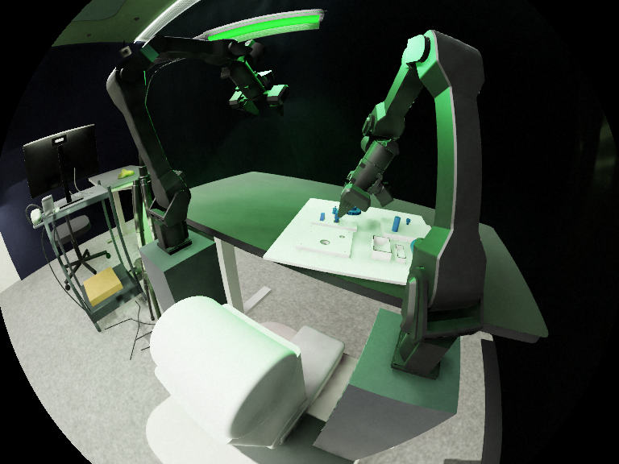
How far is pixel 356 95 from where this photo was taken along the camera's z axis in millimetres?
1048

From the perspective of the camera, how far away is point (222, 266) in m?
1.035

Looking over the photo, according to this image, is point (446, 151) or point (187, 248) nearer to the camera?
point (446, 151)

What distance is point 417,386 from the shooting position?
0.625ft

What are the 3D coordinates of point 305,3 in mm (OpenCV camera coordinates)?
(-29, -1484, 868)

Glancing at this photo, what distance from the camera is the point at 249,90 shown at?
0.467m

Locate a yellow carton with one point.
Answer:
[107,285]

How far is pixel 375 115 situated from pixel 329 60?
3.270ft

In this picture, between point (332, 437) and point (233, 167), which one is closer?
point (332, 437)

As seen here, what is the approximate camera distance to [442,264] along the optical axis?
0.560 ft

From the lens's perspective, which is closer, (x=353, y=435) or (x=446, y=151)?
(x=446, y=151)

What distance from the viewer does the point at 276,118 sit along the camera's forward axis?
4.336 feet

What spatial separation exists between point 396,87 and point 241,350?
0.451 metres

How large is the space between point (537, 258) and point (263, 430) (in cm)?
155.3

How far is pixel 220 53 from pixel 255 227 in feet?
1.395

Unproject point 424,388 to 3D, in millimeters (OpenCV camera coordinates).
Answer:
(134, 184, 186)

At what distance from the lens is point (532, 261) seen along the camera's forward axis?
830 mm

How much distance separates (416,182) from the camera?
1.090 metres
